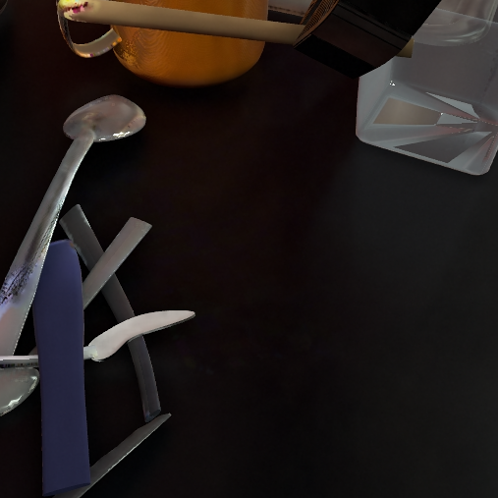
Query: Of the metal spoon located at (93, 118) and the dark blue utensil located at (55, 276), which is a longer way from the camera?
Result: The metal spoon
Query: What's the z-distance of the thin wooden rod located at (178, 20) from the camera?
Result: 337 mm
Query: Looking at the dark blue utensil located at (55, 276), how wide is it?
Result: 16 mm
